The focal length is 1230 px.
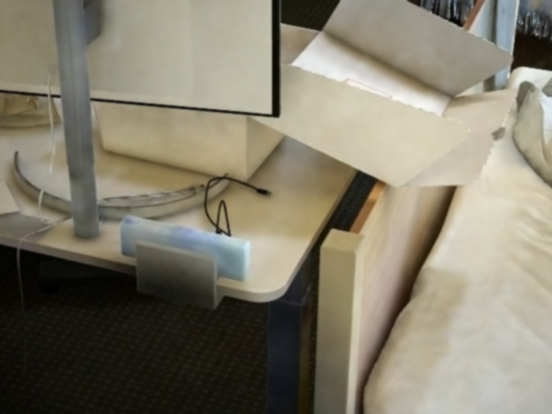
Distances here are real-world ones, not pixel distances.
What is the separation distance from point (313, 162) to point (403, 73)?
295mm

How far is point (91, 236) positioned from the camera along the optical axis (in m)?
2.078

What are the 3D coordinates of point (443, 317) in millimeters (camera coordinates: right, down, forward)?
(323, 214, 2374)

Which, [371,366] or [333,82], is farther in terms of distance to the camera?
[371,366]

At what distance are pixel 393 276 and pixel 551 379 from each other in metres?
0.364

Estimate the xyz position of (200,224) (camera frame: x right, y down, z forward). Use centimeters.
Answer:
(-13.0, 3.1, 212.5)

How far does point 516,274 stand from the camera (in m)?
2.488

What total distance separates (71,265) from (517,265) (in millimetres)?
1419

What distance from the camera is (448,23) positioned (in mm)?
2374

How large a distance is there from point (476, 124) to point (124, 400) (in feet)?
4.261

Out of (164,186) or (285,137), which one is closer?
(164,186)

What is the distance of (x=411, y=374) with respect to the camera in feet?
7.340

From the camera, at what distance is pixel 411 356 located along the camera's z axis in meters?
2.281

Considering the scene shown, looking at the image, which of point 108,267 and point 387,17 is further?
point 387,17

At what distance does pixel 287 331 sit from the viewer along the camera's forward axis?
241.2 cm

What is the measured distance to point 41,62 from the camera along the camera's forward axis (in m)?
2.035

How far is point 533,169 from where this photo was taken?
2.858 meters
